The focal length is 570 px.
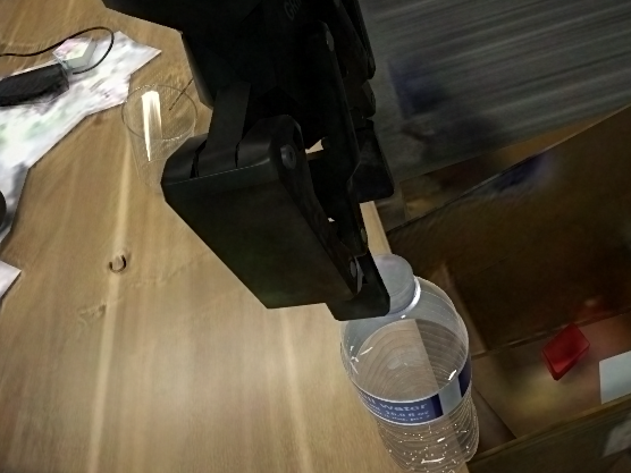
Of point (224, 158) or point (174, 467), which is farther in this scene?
point (174, 467)

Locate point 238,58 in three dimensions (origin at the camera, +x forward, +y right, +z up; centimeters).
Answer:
(13.2, -1.8, 4.1)

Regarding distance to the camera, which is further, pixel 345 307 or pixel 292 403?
pixel 292 403

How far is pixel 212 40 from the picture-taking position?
0.432 feet

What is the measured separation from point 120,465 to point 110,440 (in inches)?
1.04

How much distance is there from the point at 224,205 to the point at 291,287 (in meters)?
0.037

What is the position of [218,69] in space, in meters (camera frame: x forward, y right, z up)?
(0.135, -0.023, 0.039)

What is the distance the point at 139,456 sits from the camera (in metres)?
0.450

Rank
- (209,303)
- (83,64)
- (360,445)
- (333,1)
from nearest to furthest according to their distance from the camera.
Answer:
(333,1), (360,445), (209,303), (83,64)

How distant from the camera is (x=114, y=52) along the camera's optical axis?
3.144 ft

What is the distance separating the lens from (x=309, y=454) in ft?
1.366

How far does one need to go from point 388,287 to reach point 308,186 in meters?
0.125

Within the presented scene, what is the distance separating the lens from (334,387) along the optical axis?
1.470 ft

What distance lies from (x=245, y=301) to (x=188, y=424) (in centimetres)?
12.3

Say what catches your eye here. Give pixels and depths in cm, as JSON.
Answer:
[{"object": "white papers", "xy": [98, 85], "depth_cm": 89.2}, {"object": "black power supply", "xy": [24, 87], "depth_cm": 90.3}, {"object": "clear water bottle", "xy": [421, 411], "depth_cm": 28.5}]

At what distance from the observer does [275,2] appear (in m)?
0.138

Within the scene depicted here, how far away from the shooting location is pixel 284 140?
4.77 inches

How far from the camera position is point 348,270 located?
154 millimetres
